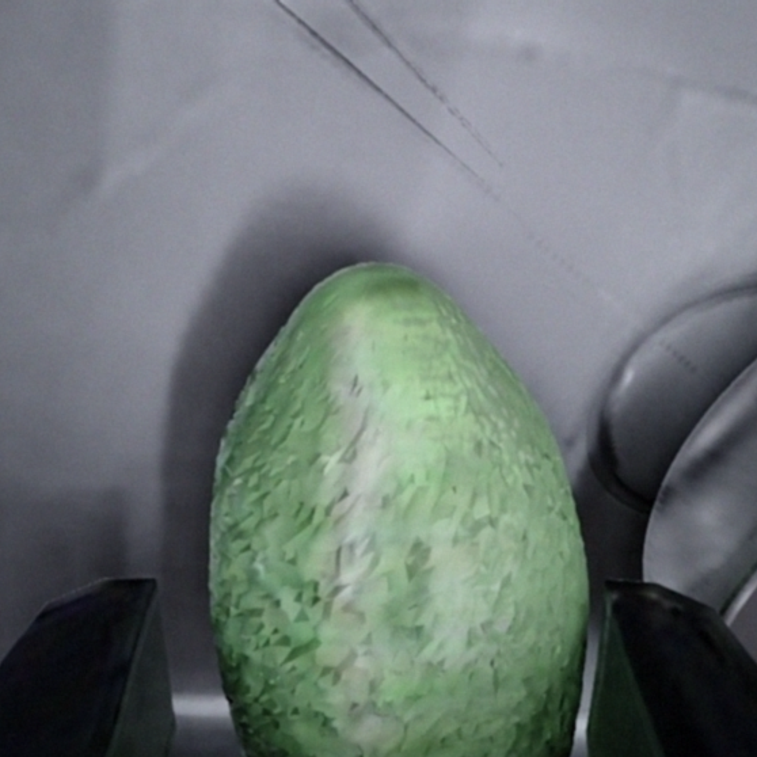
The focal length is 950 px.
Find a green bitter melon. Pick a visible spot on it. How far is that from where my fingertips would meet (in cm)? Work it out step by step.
Where the fingertips would meet: pixel (378, 642), depth ≈ 11.2 cm
Green bitter melon: pixel (333, 493), depth ≈ 8.2 cm
Forward = object depth - fingertip depth = 8.2 - 11.2 = -3.0 cm
Right of the fingertips ≈ -0.4 cm
Down from the fingertips ≈ -2.1 cm
Straight-line distance = sqrt(forward^2 + right^2 + down^2) = sqrt((-3.0)^2 + (-0.4)^2 + (-2.1)^2) = 3.7 cm
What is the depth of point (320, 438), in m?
0.082
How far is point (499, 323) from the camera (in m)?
0.115
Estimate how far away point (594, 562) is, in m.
0.143
